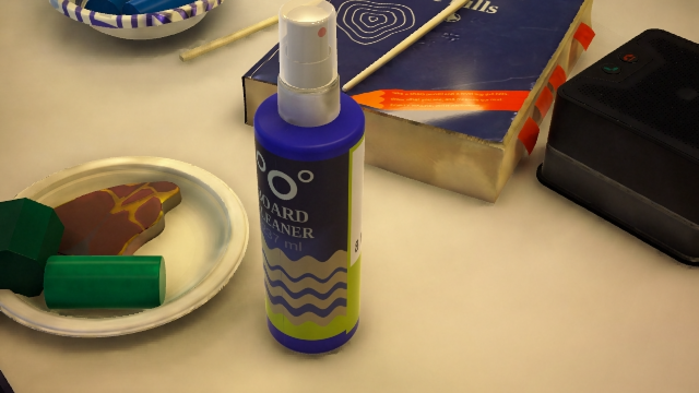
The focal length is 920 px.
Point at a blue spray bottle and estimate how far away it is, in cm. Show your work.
Location: (329, 134)
Opposite edges: (259, 213), (362, 213)
Span in pixels = 362 - 259 = 103 px
Real span ≈ 4.9 cm
Distance from the camera = focal length × real span / span in pixels = 920 × 4.9 / 103 = 43.8 cm
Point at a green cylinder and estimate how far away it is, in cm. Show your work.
Location: (113, 272)
Opposite edges: (43, 282), (165, 282)
Span in pixels = 165 - 43 = 122 px
Real span ≈ 6.3 cm
Distance from the camera = focal length × real span / span in pixels = 920 × 6.3 / 122 = 47.5 cm
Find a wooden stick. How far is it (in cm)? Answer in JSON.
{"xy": [401, 48], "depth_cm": 63.7}
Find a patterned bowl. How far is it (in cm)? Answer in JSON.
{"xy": [116, 23], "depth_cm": 68.2}
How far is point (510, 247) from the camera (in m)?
0.555
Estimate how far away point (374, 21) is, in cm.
67.6
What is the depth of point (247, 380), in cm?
47.6
